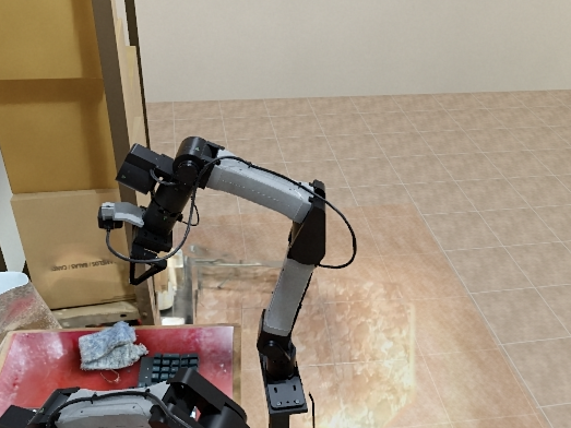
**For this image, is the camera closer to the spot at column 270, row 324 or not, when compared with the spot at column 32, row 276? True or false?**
true

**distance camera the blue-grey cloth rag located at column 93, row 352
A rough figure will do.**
4 feet

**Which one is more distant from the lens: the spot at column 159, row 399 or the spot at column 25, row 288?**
the spot at column 25, row 288

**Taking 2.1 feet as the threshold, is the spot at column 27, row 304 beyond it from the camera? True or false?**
true

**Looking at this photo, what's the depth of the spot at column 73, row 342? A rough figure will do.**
5 feet

